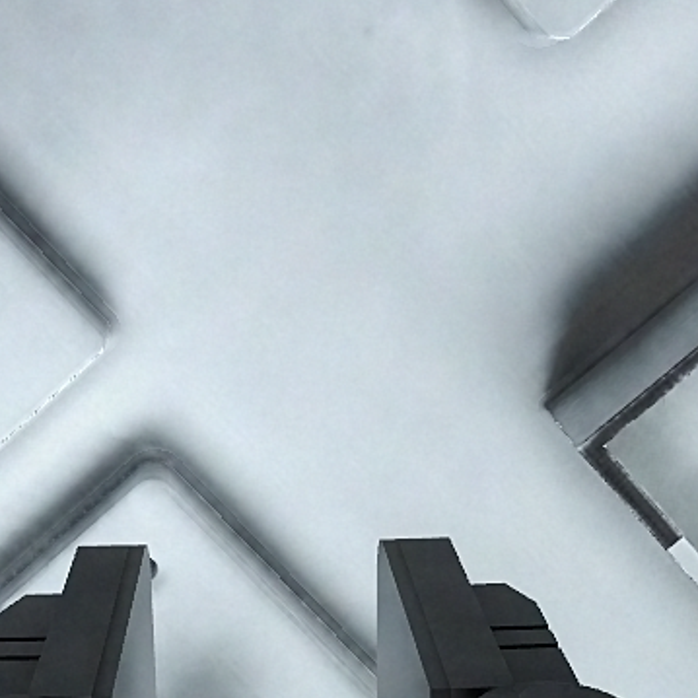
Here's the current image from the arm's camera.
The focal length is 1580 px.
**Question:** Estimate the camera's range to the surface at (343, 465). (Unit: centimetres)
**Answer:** 21.4cm.

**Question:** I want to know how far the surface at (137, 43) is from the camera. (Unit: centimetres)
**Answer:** Approximately 20.0cm.

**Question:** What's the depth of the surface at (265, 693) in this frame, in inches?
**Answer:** 8.3in.

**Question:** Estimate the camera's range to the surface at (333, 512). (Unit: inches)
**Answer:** It's roughly 8.5in from the lens.

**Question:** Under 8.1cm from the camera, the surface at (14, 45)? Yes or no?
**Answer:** no

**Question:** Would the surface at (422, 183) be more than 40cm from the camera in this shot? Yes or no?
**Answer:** no

